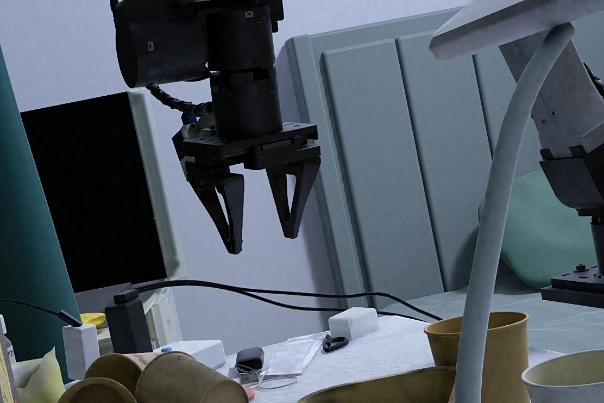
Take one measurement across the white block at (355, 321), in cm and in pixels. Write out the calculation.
Real span ~ 5.5 cm
Edges: (330, 333), (376, 312)
Span in the image = sqrt((376 - 330)**2 + (333 - 312)**2) = 51 px
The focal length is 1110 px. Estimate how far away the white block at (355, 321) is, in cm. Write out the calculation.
Distance = focal length * real span / span in the image = 1110 * 5.5 / 51 = 119.7 cm
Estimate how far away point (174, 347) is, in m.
1.222
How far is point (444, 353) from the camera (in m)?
0.740
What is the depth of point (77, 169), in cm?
249.0
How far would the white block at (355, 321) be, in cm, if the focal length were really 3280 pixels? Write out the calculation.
Distance = focal length * real span / span in the image = 3280 * 5.5 / 51 = 353.7 cm
